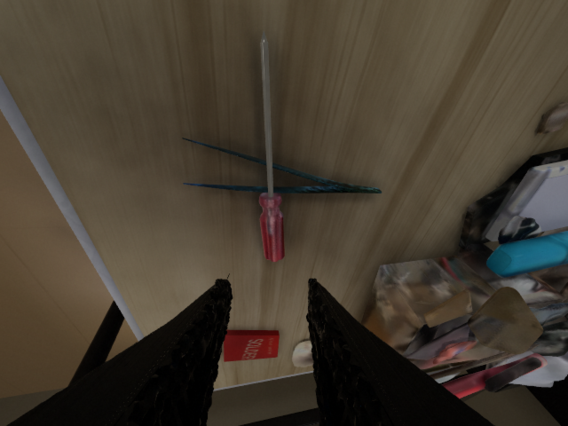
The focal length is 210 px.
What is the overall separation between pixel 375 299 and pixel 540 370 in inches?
8.87

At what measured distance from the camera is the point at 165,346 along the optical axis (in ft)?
0.16

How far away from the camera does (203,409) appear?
0.07m

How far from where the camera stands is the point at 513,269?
149 millimetres

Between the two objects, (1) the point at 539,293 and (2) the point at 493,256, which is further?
(1) the point at 539,293

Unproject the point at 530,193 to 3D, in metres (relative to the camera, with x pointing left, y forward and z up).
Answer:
(-0.178, 0.150, 0.014)

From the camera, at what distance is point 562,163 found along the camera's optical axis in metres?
0.14

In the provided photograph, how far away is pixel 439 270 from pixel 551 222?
96mm

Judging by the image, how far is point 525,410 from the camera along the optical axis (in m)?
1.05

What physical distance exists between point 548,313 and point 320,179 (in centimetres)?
19.7

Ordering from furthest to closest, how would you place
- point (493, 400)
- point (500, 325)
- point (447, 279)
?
point (493, 400), point (447, 279), point (500, 325)

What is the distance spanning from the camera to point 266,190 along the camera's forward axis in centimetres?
12.3

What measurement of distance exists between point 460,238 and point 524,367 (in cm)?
10.0

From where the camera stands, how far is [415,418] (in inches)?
1.32

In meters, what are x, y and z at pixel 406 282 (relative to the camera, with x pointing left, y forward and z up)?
(-0.107, 0.183, -0.061)

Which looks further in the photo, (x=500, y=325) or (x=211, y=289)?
(x=500, y=325)

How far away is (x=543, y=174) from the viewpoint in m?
0.14
